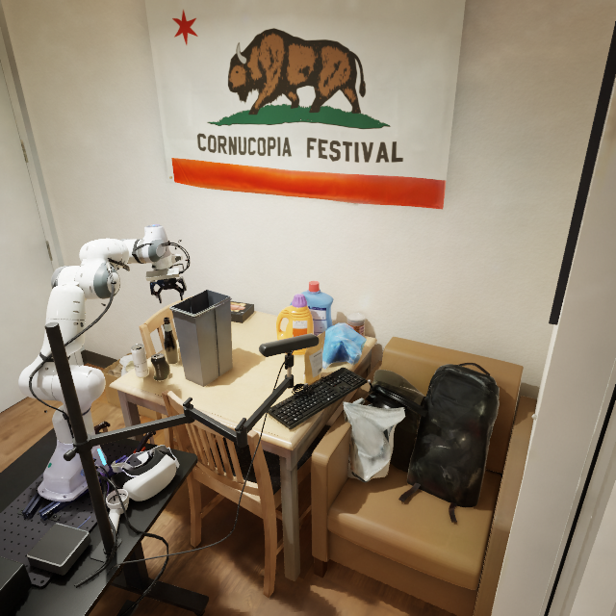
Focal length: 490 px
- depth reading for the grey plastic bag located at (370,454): 2.01 m.
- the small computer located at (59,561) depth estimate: 1.32 m.
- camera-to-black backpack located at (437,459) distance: 1.96 m.
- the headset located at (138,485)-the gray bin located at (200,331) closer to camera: The headset.
